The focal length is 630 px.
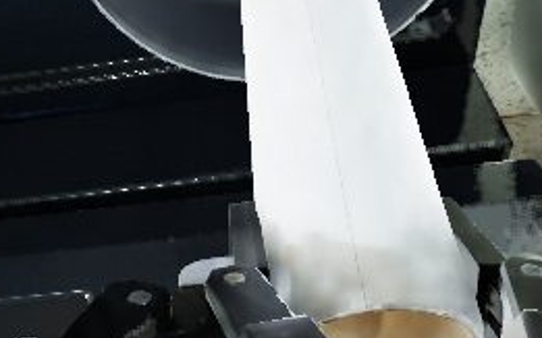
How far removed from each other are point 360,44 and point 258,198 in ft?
0.168

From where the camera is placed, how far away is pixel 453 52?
1.506 feet

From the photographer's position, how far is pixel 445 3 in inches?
17.31

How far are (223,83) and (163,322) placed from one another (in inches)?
14.10

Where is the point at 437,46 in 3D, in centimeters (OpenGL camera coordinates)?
(11.5, 8.6, -45.3)

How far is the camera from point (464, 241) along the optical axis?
14.5 cm

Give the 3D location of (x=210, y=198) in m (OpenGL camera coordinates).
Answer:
(-0.037, -0.018, -0.385)

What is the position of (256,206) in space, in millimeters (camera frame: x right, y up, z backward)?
(-4, -9, -161)

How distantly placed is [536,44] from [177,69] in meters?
0.255

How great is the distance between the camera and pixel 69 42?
1.419 feet

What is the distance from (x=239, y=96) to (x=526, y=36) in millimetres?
213

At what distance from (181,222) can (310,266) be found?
9.57 inches

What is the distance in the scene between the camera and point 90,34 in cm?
42.9

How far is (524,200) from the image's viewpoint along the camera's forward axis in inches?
13.91

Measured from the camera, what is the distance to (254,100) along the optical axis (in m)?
0.180

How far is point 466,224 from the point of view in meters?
0.153

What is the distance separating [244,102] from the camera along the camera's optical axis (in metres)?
0.457

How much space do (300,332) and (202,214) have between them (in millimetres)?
275
